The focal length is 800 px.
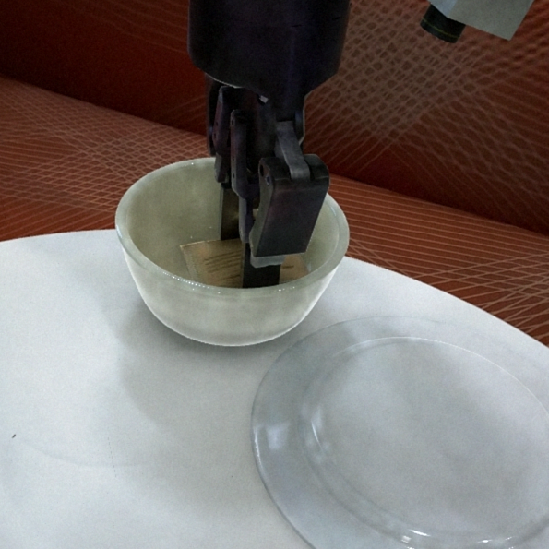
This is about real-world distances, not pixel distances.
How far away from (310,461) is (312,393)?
4.3 centimetres

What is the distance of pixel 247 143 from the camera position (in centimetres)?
39.1

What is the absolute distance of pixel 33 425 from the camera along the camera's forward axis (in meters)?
0.40

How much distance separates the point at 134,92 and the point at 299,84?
86.5 cm

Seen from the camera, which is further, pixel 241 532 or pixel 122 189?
pixel 122 189

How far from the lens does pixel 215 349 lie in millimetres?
458

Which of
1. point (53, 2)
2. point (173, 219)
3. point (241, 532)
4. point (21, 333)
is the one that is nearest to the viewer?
point (241, 532)

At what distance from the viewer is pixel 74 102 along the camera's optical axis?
1.20 meters

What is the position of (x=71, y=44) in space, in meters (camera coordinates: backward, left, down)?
(-1.176, 0.300, -0.340)

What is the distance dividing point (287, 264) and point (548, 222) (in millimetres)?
701

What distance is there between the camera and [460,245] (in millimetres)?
1027

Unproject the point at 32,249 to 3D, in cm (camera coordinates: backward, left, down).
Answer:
(-50.8, 15.4, -1.6)

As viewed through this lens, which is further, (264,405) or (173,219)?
(173,219)

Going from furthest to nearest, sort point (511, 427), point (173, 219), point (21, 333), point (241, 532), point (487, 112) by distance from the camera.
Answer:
point (487, 112)
point (173, 219)
point (21, 333)
point (511, 427)
point (241, 532)

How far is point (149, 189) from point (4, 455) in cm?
17.3

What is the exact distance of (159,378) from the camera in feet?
1.43

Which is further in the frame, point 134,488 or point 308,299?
point 308,299

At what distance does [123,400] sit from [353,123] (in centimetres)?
74.3

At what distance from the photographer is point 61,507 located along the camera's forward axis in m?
0.37

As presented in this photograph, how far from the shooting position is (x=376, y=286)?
518 mm

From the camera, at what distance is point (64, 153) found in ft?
3.56

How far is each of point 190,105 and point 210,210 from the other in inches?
26.82

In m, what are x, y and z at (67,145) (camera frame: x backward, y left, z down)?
(-1.104, 0.287, -0.179)
